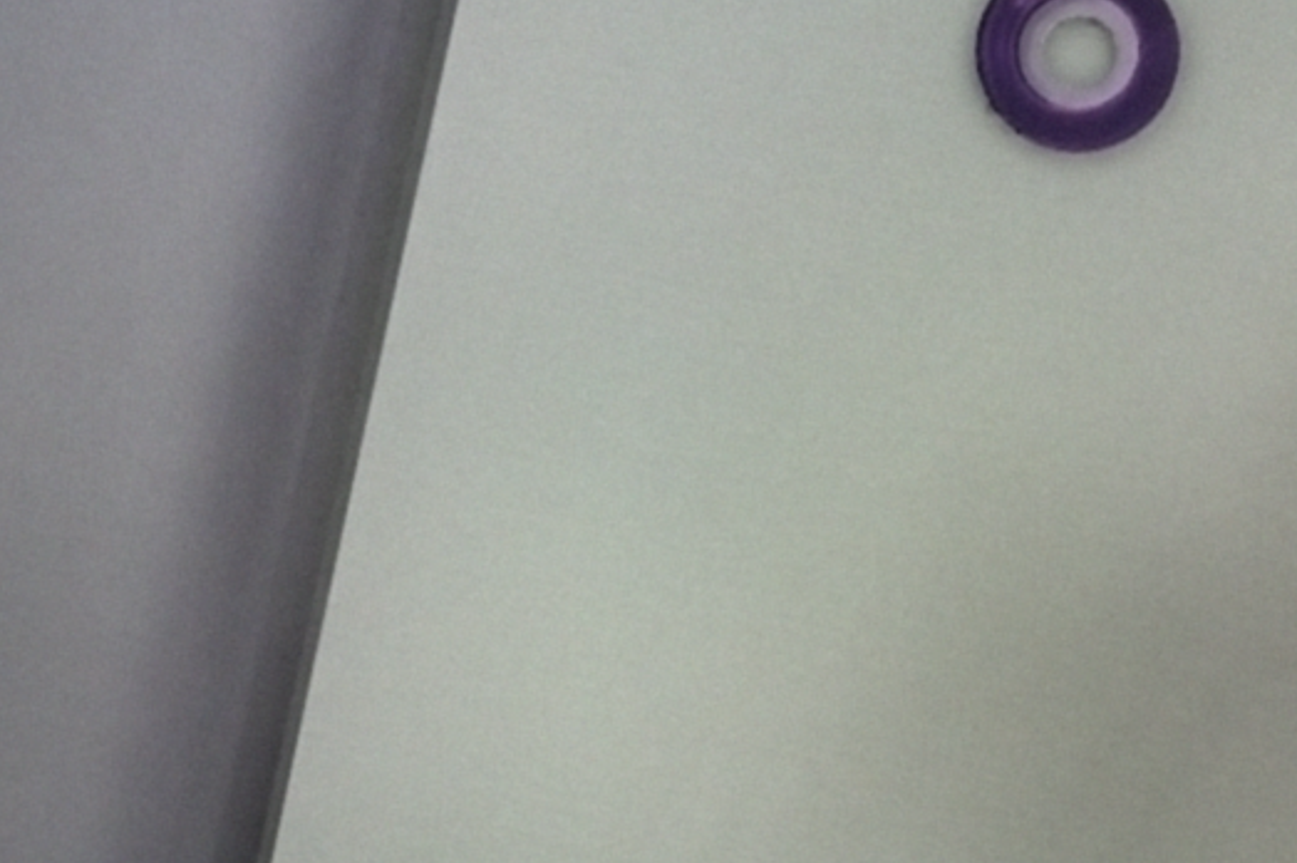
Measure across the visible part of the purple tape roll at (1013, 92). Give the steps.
Real span: about 7.0 cm
Edge pixels: (984, 7), (1167, 99)
Span in pixels = sqrt((1167 - 984)^2 + (99 - 7)^2) = 205 px
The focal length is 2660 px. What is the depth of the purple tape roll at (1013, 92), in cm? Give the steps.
Depth = focal length * real span / span in pixels = 2660 * 7.0 / 205 = 90.8 cm
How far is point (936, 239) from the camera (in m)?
0.92
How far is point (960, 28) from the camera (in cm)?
92.7
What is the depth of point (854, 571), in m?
0.90
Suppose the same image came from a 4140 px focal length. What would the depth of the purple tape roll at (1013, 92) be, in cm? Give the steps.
Depth = focal length * real span / span in pixels = 4140 * 7.0 / 205 = 141.4 cm
